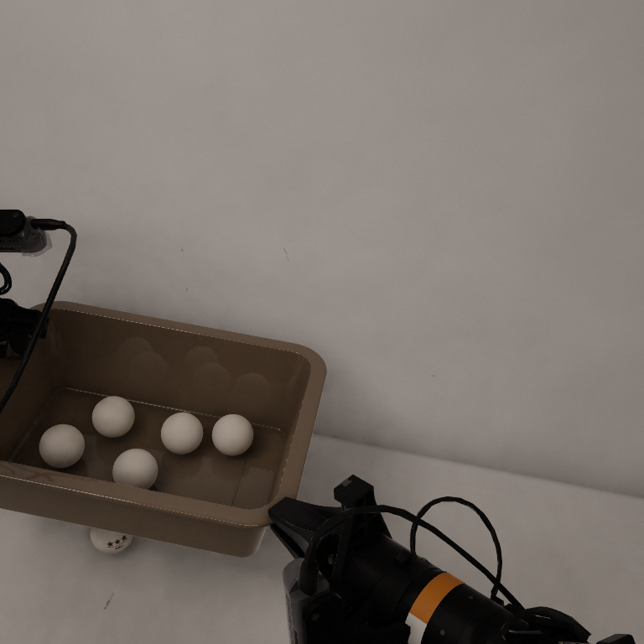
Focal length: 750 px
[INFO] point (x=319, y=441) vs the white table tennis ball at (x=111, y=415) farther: point (x=319, y=441)
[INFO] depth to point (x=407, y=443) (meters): 0.875
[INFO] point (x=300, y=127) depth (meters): 0.666
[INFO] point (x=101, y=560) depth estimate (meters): 0.718
